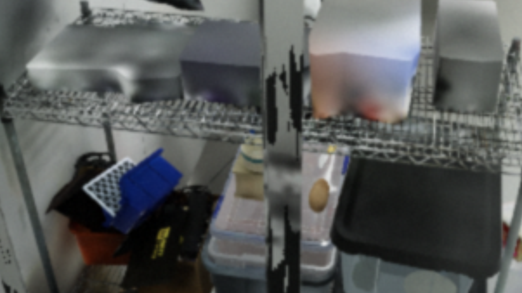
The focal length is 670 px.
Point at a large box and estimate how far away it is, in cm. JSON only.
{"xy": [378, 52], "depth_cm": 154.6}
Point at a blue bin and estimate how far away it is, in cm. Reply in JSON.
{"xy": [148, 191], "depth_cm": 212.3}
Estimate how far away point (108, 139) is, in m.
2.387
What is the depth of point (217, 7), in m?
4.029
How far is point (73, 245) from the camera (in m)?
2.353
